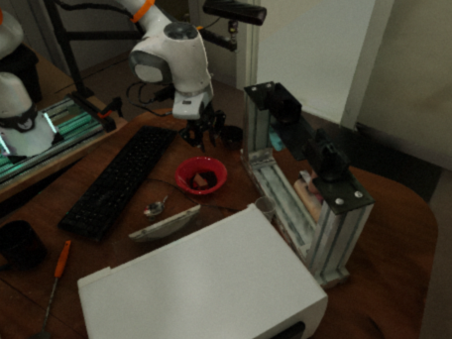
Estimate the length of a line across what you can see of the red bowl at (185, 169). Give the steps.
Real size ~ 14.5 cm
Edges: (174, 175), (226, 175)
Size in the image = 226 - 174 = 52 px
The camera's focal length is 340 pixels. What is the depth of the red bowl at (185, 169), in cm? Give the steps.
Depth = focal length * real size / size in the image = 340 * 14.5 / 52 = 94.8 cm
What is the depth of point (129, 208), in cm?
93.4
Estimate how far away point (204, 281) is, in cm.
55.9
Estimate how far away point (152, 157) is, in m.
1.042
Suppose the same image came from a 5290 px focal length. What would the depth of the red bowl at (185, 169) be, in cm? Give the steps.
Depth = focal length * real size / size in the image = 5290 * 14.5 / 52 = 1475.1 cm
